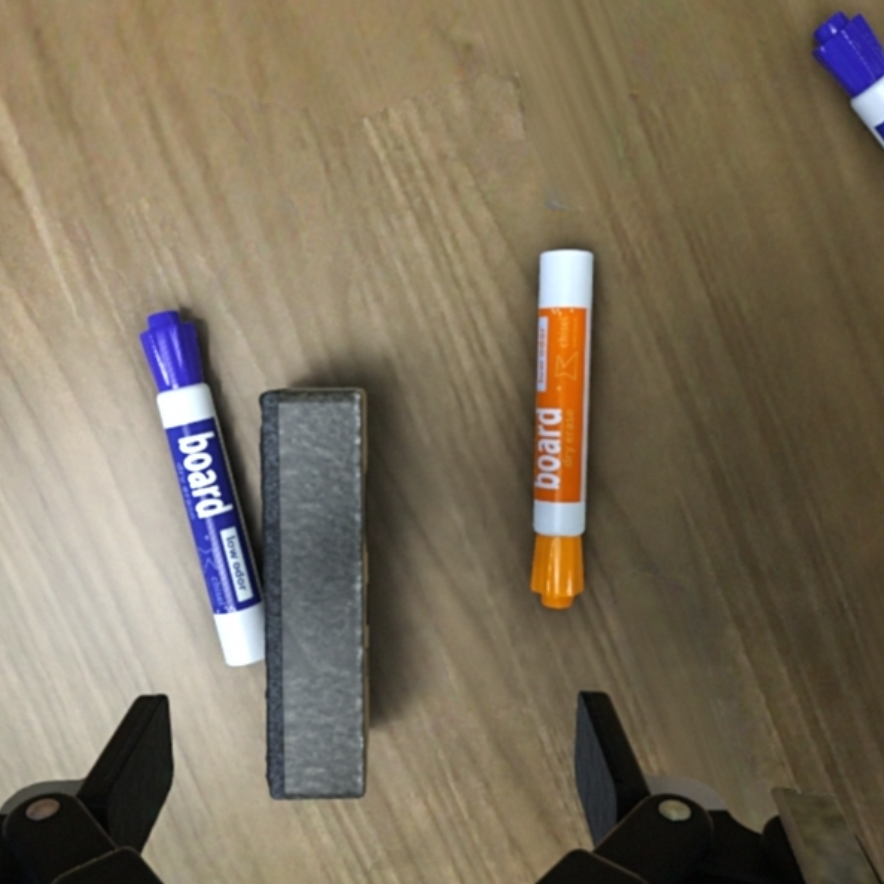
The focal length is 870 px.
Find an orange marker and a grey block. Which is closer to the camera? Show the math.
Orange marker: at (561, 423), depth ~ 28.8 cm
Grey block: at (304, 558), depth ~ 25.5 cm
Compare the depths: 25.5 < 28.8
Answer: grey block
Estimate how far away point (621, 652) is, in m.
0.31
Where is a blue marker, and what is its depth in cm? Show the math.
Pixel: (234, 619)
Opposite edges: (181, 386), (253, 662)
Size in the image = sqrt((253 - 181)**2 + (662 - 386)**2) = 285 px
Actual size ~ 9.5 cm
Distance from the camera = focal length * actual size / size in the image = 870 * 9.5 / 285 = 29.0 cm
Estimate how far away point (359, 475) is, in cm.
25.4
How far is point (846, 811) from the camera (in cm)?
32.3
